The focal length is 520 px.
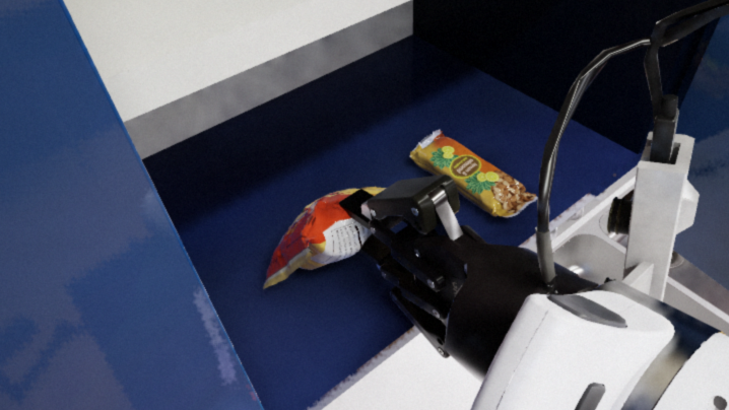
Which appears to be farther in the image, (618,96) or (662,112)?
(618,96)

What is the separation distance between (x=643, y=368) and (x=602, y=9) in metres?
0.372

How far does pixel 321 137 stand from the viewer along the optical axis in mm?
557

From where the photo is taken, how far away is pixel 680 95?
0.465m

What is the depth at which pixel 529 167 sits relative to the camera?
1.655ft

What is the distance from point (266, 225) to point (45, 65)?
35.5cm

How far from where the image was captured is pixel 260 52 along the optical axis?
0.214 m

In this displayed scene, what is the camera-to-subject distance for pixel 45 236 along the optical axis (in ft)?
0.479

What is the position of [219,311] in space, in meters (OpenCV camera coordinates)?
(-0.113, 0.083, 0.414)

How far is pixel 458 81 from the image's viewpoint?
0.614 meters

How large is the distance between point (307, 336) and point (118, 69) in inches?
10.15

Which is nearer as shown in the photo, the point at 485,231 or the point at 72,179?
the point at 72,179

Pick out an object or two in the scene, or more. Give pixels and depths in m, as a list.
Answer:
- packaged snack (496,190): 0.453 m

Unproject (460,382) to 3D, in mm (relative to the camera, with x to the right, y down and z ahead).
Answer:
(189, 348, 1029)

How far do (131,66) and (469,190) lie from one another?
0.328 metres

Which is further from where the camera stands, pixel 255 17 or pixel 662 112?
pixel 662 112

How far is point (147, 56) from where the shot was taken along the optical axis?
191mm

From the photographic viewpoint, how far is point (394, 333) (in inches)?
15.37
